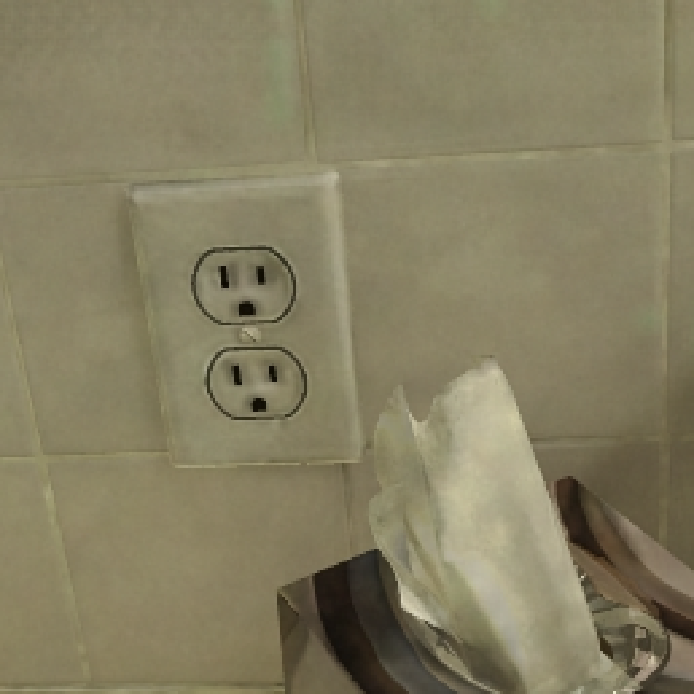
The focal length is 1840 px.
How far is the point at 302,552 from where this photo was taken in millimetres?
683

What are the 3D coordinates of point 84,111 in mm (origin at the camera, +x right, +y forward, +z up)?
(-84, 591, 76)

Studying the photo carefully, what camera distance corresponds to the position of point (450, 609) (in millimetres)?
521

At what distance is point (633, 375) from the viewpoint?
2.080 ft

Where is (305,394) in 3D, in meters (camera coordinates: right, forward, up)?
(-0.015, 0.638, -0.016)

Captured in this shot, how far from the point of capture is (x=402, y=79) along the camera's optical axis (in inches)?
22.83

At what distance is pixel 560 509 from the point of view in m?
0.59

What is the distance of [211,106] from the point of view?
1.929ft

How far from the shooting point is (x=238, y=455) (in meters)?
0.65

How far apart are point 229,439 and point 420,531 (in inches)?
5.44

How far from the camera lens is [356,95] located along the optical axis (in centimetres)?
58.4
